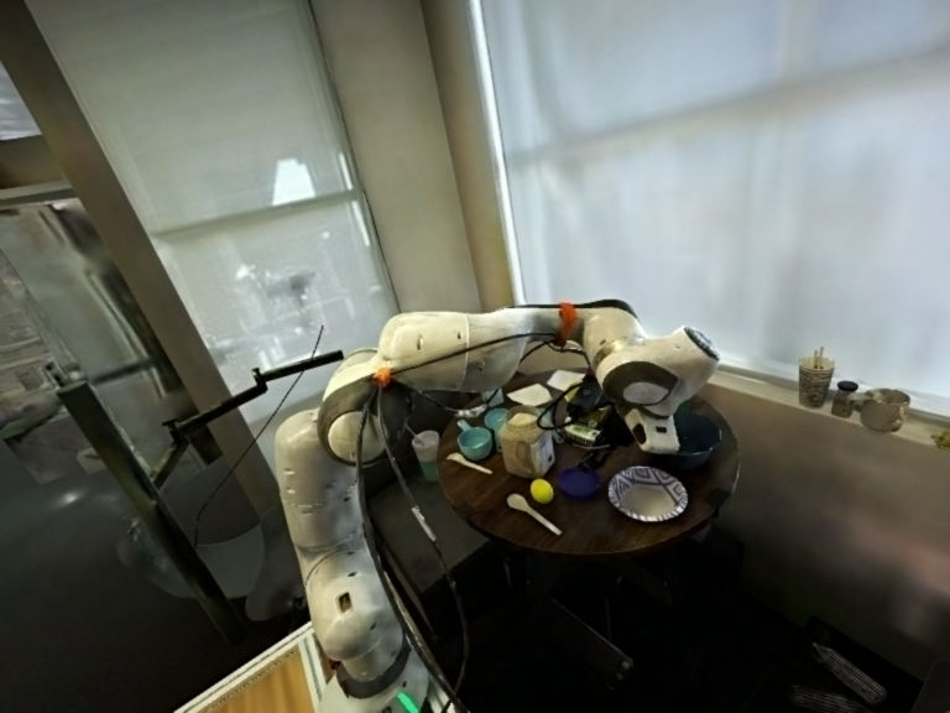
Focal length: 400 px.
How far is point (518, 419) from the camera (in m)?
0.967
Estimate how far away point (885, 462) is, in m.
1.151
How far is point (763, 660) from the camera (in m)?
1.428
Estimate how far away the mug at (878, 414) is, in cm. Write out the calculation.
Actual size ≈ 12.6 cm
Edges: (878, 388), (878, 432)
Size in pixels = 432 - 388 = 44 px
Distance from the camera = focal length × actual size / size in pixels = 400 × 12.6 / 44 = 114.5 cm
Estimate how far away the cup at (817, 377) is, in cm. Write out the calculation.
Actual size ≈ 16.7 cm
Edges: (817, 356), (817, 409)
Size in pixels = 409 - 356 = 53 px
Distance from the camera = focal length × actual size / size in pixels = 400 × 16.7 / 53 = 126.0 cm
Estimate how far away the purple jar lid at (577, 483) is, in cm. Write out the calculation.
Actual size ≈ 9.3 cm
Edges: (558, 483), (599, 483)
Size in pixels = 599 - 558 = 41 px
Distance from the camera = focal length × actual size / size in pixels = 400 × 9.3 / 41 = 90.7 cm
